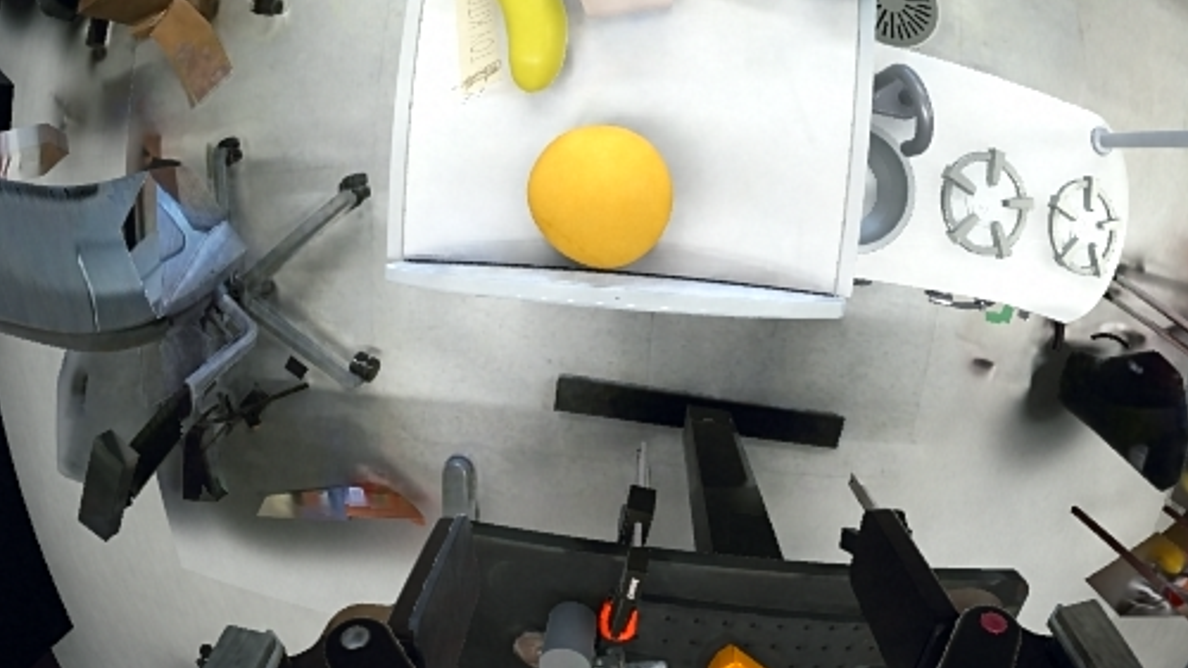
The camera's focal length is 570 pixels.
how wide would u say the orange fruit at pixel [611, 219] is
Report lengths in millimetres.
63 mm.
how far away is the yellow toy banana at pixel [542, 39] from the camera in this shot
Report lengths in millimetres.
232 mm.
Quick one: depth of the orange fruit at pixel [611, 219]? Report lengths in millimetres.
229 mm.
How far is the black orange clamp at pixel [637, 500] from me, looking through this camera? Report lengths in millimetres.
511 mm.
